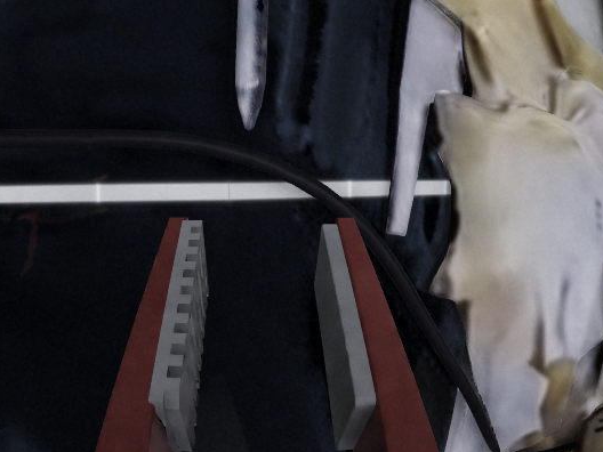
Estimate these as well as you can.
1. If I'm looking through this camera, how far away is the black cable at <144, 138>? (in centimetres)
Roughly 12.6 centimetres
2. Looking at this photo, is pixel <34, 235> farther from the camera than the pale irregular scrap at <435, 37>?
No
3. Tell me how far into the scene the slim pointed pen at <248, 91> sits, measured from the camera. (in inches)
Roughly 5.2 inches
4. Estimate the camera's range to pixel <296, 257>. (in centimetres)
Roughly 15.6 centimetres
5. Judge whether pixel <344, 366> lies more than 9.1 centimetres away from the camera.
No
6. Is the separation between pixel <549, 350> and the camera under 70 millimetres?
No
